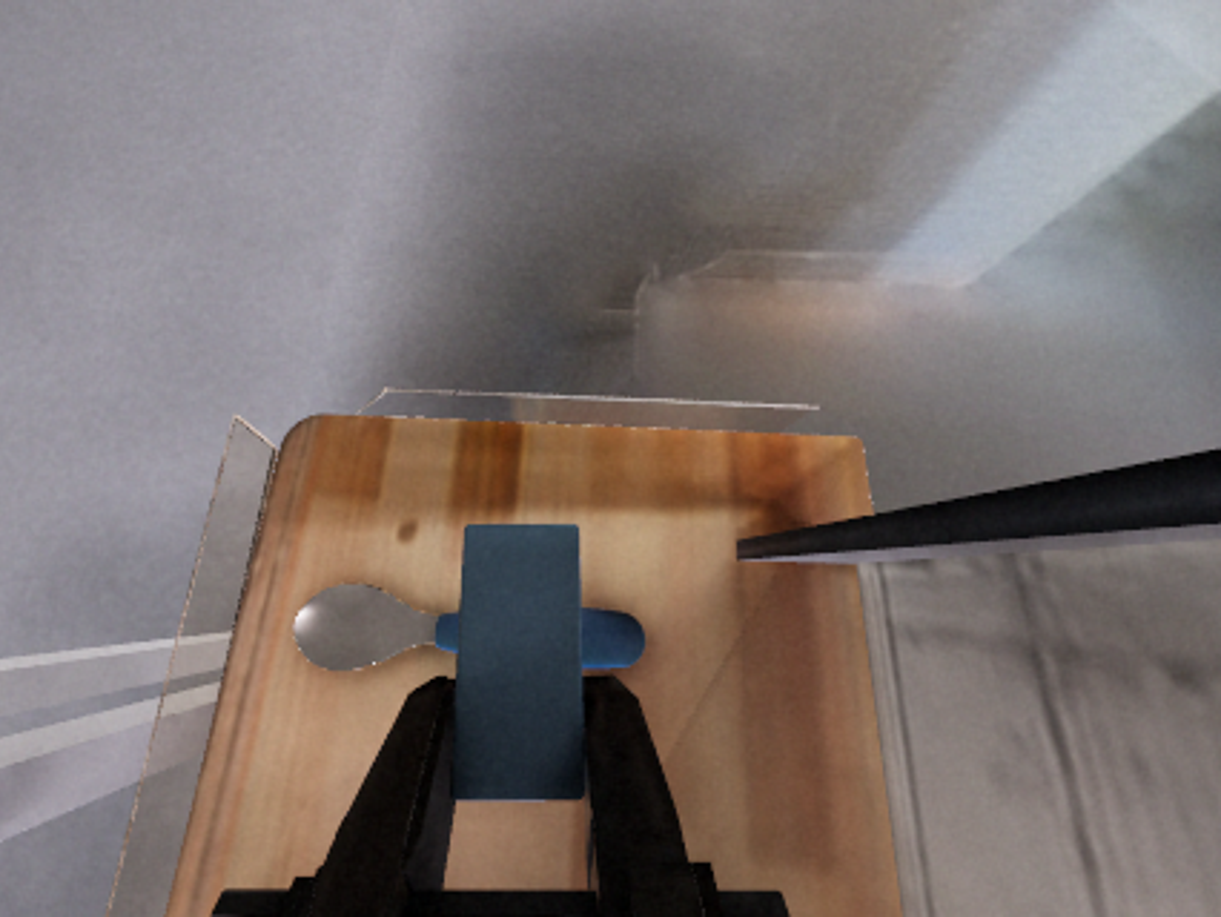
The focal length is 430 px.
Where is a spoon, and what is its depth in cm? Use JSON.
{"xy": [331, 620], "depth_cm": 16.8}
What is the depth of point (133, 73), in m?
1.080
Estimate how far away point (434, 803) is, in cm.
8.5
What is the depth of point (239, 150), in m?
0.997
